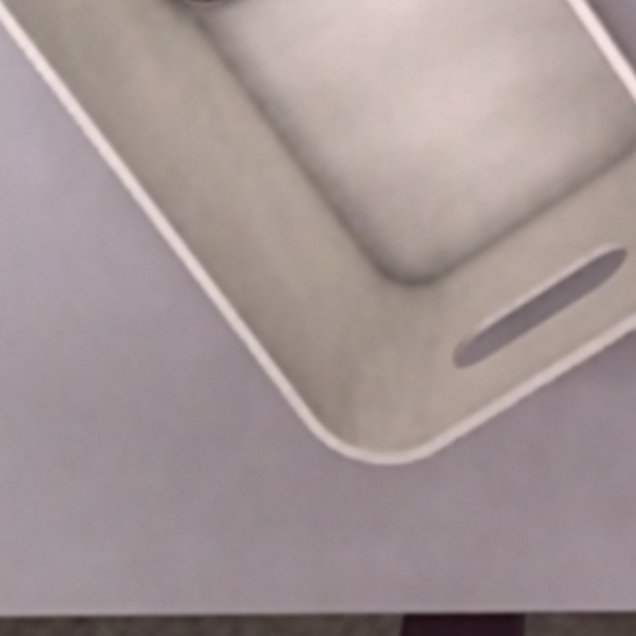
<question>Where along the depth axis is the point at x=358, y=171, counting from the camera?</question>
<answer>0.391 m</answer>
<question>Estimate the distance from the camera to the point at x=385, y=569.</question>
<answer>0.430 m</answer>
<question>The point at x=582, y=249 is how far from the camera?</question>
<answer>0.345 m</answer>
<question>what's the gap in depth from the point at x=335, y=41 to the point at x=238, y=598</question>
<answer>0.058 m</answer>
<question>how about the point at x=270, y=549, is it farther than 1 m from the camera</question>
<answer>no</answer>
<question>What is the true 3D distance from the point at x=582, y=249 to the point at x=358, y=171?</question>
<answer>0.071 m</answer>
